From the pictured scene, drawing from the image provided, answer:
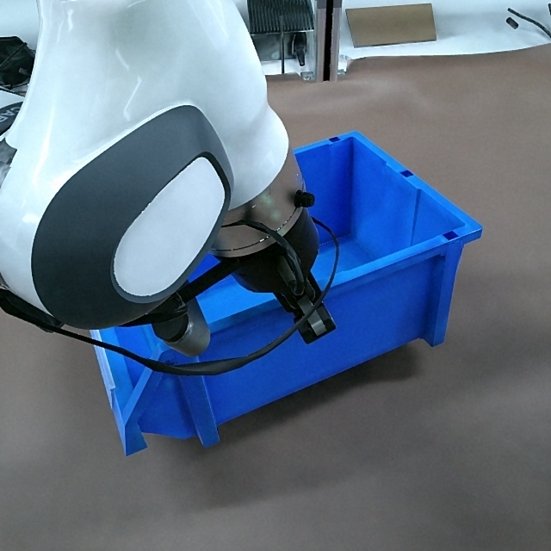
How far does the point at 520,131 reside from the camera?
3.042 feet

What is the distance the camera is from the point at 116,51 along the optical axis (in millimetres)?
225

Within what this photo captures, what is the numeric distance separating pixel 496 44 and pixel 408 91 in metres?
0.257

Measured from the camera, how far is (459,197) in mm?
844

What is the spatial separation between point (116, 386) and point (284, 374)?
16.7 cm

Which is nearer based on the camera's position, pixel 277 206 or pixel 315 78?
pixel 277 206

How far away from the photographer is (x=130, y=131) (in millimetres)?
233

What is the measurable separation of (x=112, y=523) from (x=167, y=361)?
0.747 ft

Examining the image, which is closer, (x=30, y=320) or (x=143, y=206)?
(x=143, y=206)

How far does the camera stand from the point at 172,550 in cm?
57.0

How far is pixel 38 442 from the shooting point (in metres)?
0.642

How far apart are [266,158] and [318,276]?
433 millimetres

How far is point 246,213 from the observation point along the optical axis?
323mm

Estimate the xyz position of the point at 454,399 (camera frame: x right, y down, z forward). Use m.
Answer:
(0.210, 0.146, 0.655)

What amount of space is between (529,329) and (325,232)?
293 mm

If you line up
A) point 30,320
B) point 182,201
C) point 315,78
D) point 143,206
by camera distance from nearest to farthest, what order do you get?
point 143,206, point 182,201, point 30,320, point 315,78

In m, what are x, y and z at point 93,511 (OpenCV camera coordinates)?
(-0.195, 0.253, 0.595)

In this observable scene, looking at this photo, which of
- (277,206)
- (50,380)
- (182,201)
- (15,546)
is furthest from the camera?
(50,380)

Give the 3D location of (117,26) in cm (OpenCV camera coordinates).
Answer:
(-6.3, -9.9, 22.1)

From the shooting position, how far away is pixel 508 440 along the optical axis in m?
0.624

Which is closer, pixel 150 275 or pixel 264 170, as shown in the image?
pixel 150 275

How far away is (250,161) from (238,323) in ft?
0.669

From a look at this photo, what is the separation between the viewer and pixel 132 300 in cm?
24.7
